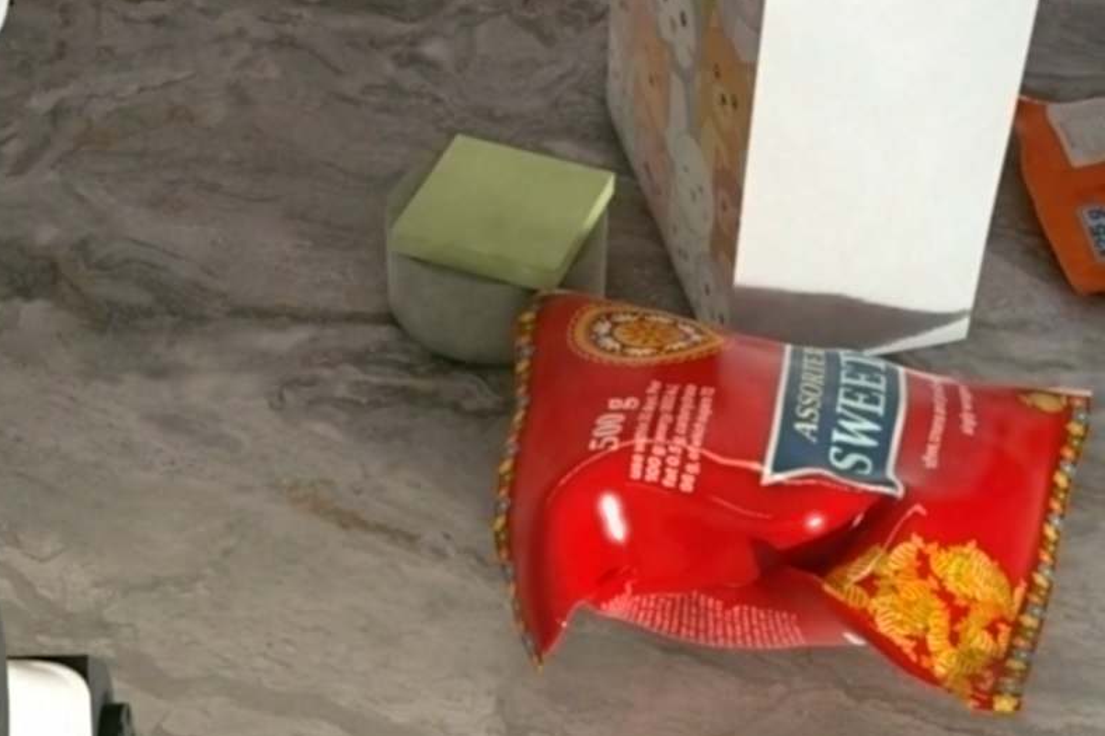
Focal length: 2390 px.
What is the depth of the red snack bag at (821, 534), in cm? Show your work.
Physical size ≈ 21.4 cm
Edges: (499, 472), (1054, 580)
Size in pixels = √((1054 - 499)² + (580 - 472)²) = 565 px
Depth = focal length · physical size / size in pixels = 2390 · 21.4 / 565 = 90.5 cm
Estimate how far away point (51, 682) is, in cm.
67.9
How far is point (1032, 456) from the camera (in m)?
0.944
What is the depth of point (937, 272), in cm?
103.0
